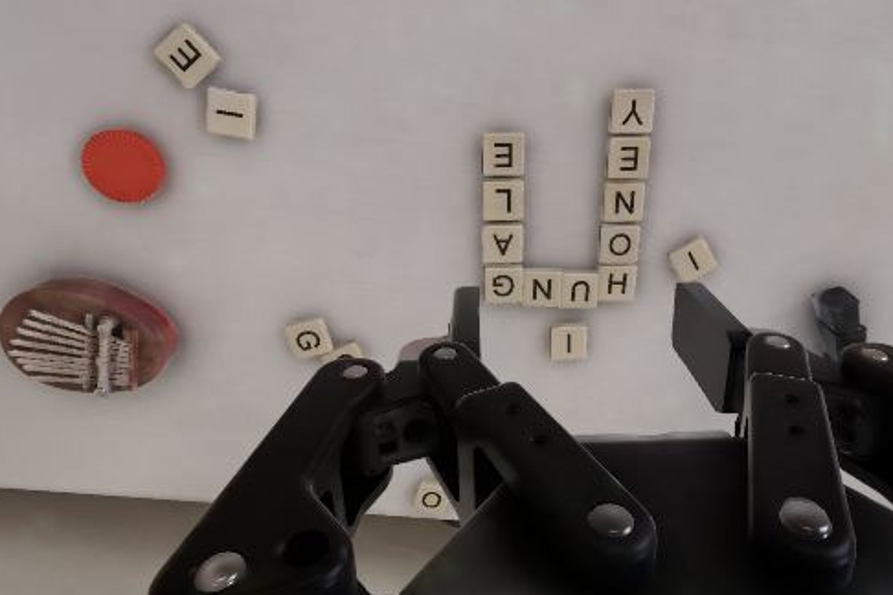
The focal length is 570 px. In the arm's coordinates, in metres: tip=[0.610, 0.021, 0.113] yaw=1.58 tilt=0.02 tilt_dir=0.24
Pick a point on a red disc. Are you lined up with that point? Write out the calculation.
Red disc: at (129, 157)
Where the gripper would land: (534, 210)
Error right in the picture ≈ -0.178 m
Error up in the picture ≈ 0.029 m
Picture right, in the arm's axes = (cos(yaw), sin(yaw)) = (cos(1.58), sin(1.58)) = (-0.009, 1.000)
Picture up, in the arm's axes = (-sin(yaw), cos(yaw)) = (-1.000, -0.009)
Move = error right · picture right + error up · picture up = -0.178 · (-0.009, 1.000) + 0.029 · (-1.000, -0.009) = (-0.027, -0.178) m
Goal = tip + move = (0.610, 0.021) + (-0.027, -0.178) = (0.583, -0.157) m
Distance to move = √((-0.027)² + (-0.178)²) = 0.180 m
Lined up (within 0.02 m)? 0.180 ≥ 0.02, so no
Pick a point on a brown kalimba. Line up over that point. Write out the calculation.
Brown kalimba: at (67, 331)
Where the gripper would land: (534, 210)
Error right in the picture ≈ -0.210 m
Error up in the picture ≈ -0.045 m
Picture right, in the arm's axes = (cos(yaw), sin(yaw)) = (cos(1.58), sin(1.58)) = (-0.009, 1.000)
Picture up, in the arm's axes = (-sin(yaw), cos(yaw)) = (-1.000, -0.009)
Move = error right · picture right + error up · picture up = -0.210 · (-0.009, 1.000) + (-0.045) · (-1.000, -0.009) = (0.047, -0.210) m
Goal = tip + move = (0.610, 0.021) + (0.047, -0.210) = (0.657, -0.189) m
Distance to move = √(0.047² + (-0.210)²) = 0.215 m
Lined up to begin with (within 0.02 m)? 0.215 ≥ 0.02, so no
